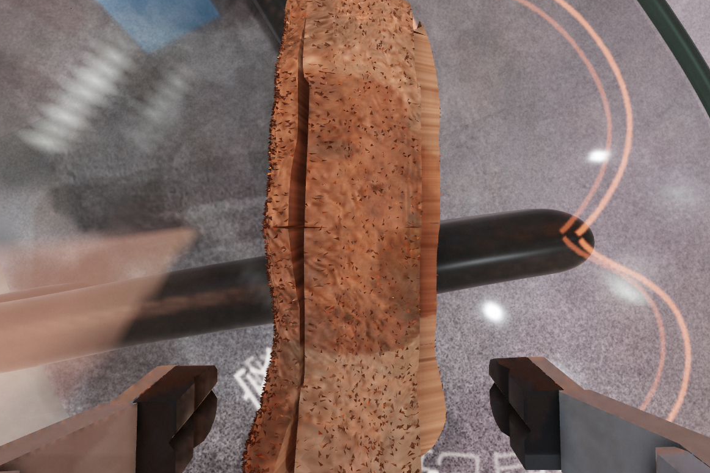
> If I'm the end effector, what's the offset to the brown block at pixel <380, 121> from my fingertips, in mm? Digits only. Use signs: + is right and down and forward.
8, -79, 6
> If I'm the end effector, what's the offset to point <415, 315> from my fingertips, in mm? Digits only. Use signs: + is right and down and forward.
20, -14, 13
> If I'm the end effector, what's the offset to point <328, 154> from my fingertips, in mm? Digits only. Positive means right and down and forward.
-9, -69, 7
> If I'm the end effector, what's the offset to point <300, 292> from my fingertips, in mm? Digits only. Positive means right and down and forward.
-19, -23, 11
